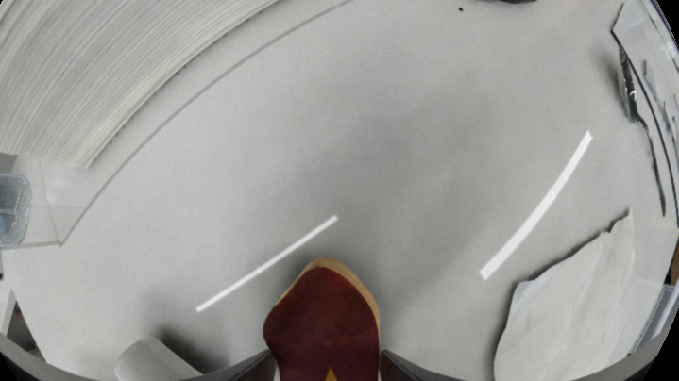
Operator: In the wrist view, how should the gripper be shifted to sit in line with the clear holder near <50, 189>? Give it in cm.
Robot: 21.1 cm to the left and 6.1 cm up in the tool frame.
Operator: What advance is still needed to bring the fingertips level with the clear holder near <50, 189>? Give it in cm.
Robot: 3.9 cm in the pointing direction.
